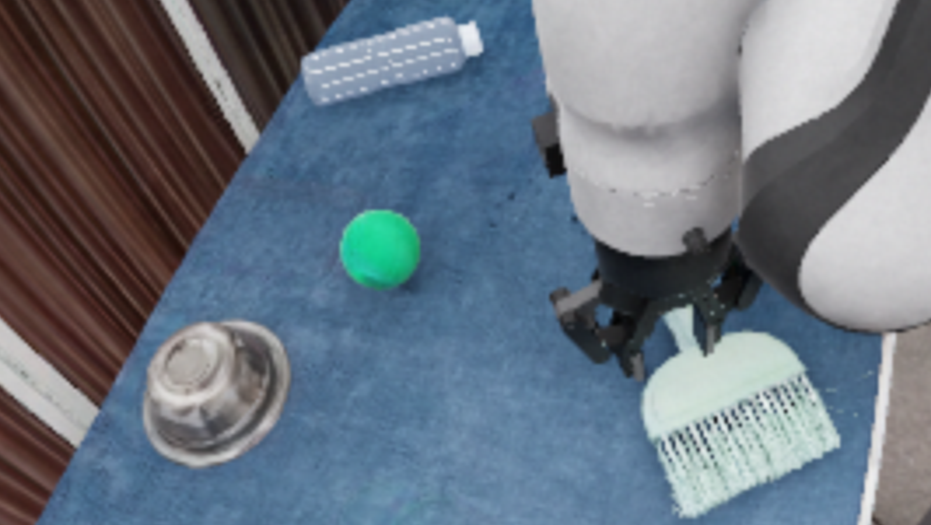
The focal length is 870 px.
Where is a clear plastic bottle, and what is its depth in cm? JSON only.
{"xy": [397, 57], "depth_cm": 83.0}
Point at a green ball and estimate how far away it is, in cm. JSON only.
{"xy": [379, 253], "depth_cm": 66.6}
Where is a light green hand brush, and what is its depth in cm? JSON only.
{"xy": [757, 358], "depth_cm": 57.4}
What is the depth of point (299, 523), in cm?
59.3
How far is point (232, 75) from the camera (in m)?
1.201
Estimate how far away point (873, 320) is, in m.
0.260
